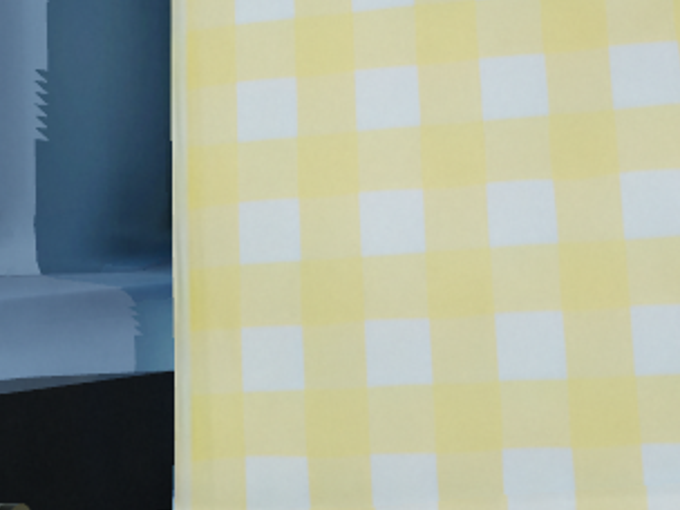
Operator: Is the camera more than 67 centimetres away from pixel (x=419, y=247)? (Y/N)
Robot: N
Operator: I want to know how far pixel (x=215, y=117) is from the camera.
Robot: The camera is 40.0 centimetres from pixel (x=215, y=117).
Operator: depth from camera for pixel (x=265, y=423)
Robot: 38.5 centimetres from the camera.
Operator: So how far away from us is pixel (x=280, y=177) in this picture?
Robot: 39.0 centimetres or so.
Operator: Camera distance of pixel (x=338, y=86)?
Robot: The depth is 38.6 centimetres.
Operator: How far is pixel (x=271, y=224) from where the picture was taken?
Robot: That's 39.0 centimetres.
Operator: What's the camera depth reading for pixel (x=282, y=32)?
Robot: It's roughly 39.5 centimetres from the lens.
